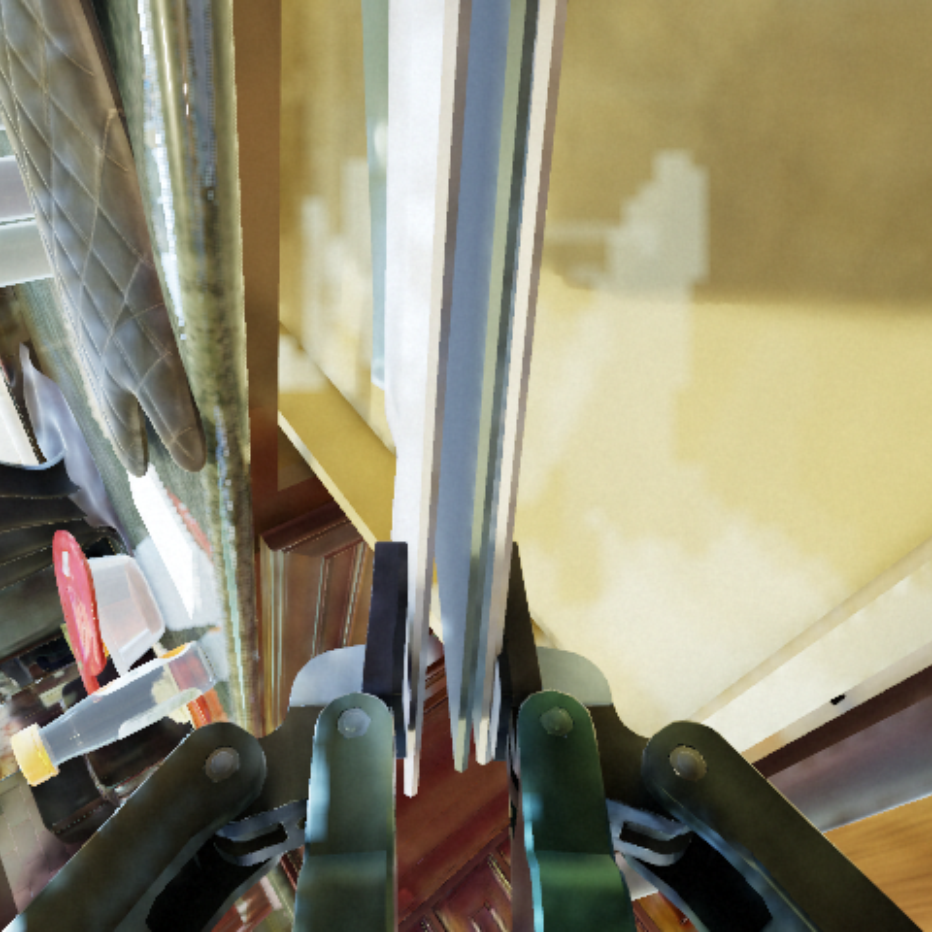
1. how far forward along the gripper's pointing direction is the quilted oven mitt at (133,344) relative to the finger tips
0.220 meters or so.
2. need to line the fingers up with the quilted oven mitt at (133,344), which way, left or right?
Pretty sure it's left.
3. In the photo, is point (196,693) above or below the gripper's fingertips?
In the photo, point (196,693) is below the gripper's fingertips.
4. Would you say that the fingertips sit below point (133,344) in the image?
Yes.
